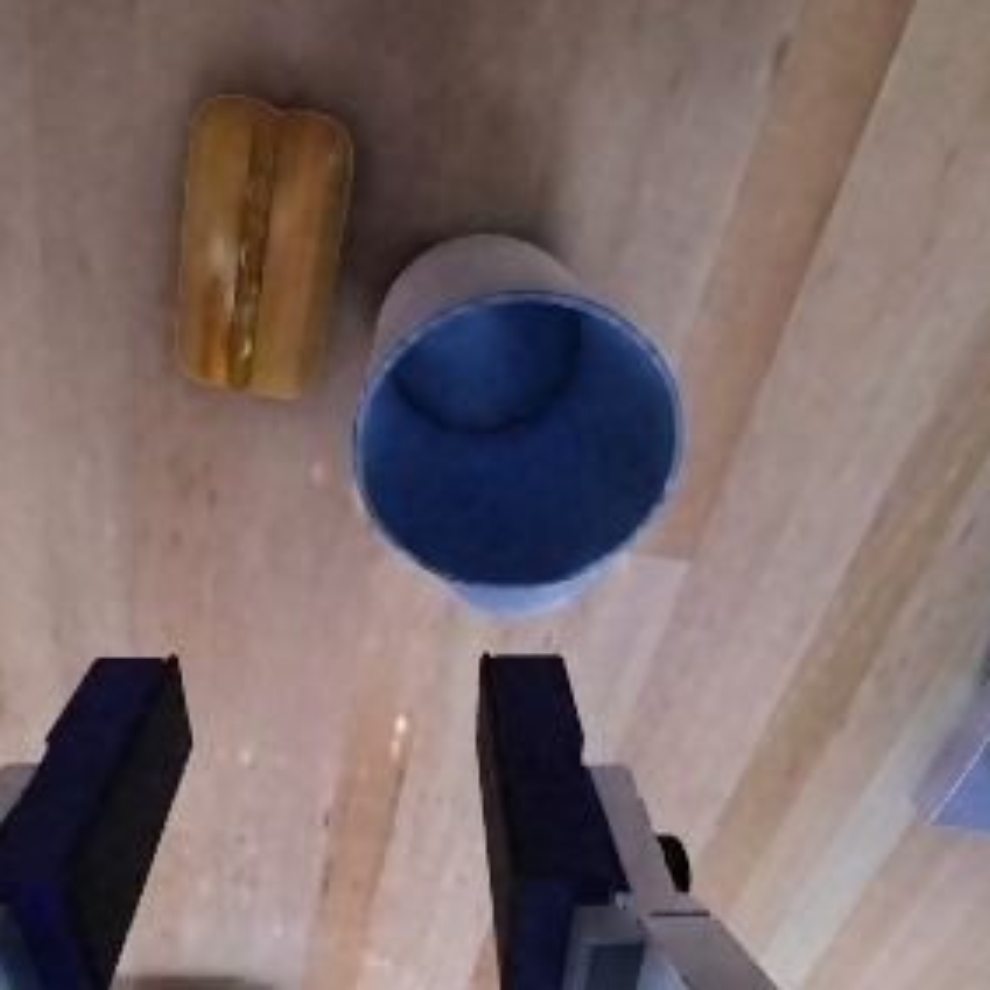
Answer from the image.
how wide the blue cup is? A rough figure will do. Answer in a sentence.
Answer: The width across the blue cup works out to 9 centimetres.
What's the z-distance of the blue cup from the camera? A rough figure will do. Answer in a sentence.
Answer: The photo places the blue cup at a depth of 24 centimetres.
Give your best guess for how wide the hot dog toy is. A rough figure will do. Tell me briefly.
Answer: The hot dog toy is roughly 5 centimetres across.
